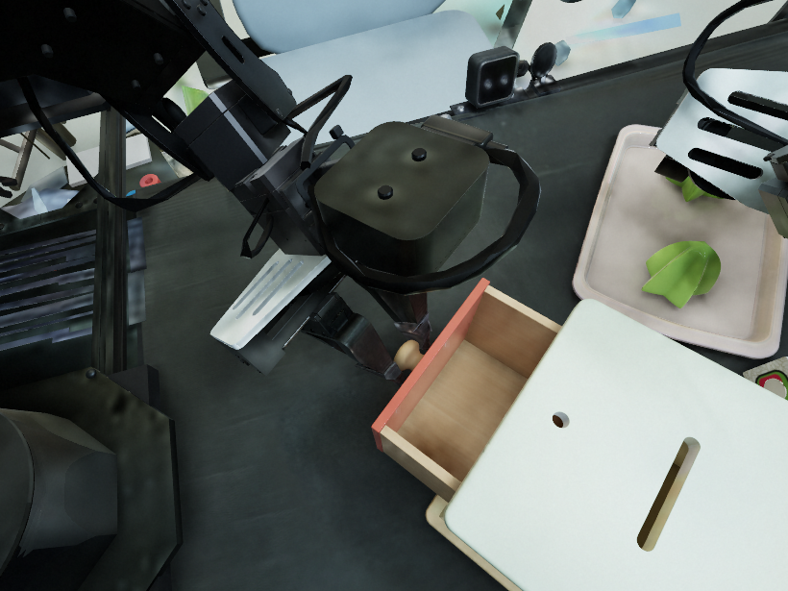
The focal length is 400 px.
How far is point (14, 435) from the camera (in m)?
0.22
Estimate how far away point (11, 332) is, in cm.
38.2
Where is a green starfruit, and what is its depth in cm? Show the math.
Pixel: (678, 282)
Endpoints: (664, 247), (692, 294)
Apparent span = sqrt((692 - 664)**2 + (294 - 247)**2) = 55 px
Physical span ~ 4.4 cm
Distance = focal length * physical span / apparent span = 400 * 4.4 / 55 = 32.0 cm
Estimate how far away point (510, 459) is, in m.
0.20
